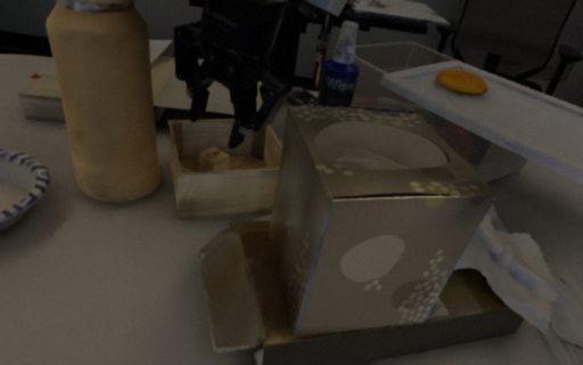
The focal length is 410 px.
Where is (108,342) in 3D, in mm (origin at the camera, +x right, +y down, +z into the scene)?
(-147, 128, 332)

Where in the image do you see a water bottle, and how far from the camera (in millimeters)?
(116, 48), 385 millimeters

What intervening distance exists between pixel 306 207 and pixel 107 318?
20.8 cm

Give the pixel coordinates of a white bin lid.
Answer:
(535, 116)

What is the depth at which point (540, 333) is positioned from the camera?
15.51 inches

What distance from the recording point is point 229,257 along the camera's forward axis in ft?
1.177

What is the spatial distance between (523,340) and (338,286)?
0.229 m

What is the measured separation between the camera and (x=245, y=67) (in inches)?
16.23

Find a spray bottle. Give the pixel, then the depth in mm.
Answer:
[334, 78], 560 mm

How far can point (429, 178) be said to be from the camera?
0.255 meters

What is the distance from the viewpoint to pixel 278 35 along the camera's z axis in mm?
938

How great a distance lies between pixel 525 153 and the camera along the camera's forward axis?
18.41 inches

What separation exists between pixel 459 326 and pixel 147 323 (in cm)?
26.5

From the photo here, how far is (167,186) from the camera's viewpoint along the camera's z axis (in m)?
0.517

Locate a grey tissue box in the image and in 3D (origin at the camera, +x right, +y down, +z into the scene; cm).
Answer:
(334, 217), at (2.4, 2.0, 23.4)

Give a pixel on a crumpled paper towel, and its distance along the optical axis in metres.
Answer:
(507, 277), 0.370 metres

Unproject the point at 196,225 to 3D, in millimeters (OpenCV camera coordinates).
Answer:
(-106, 48, 463)

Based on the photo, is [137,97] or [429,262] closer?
[429,262]

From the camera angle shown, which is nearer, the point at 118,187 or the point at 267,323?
the point at 267,323

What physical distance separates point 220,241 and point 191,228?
0.308 ft

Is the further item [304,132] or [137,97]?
[137,97]

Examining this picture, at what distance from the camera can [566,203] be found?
605 mm
